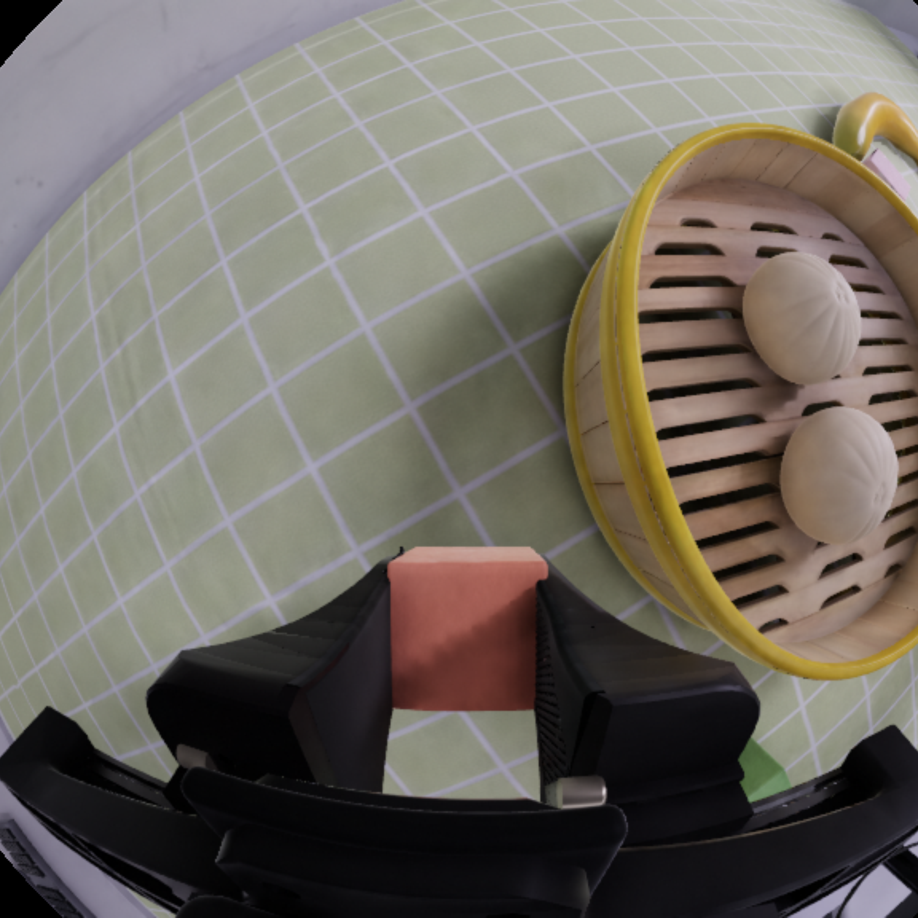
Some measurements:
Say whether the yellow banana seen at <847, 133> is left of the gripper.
no
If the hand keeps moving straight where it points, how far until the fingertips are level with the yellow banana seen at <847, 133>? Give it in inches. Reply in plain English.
Roughly 4.3 in ahead of the tips.
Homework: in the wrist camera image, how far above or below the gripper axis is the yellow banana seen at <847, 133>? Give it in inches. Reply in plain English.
Move 9.2 in up.
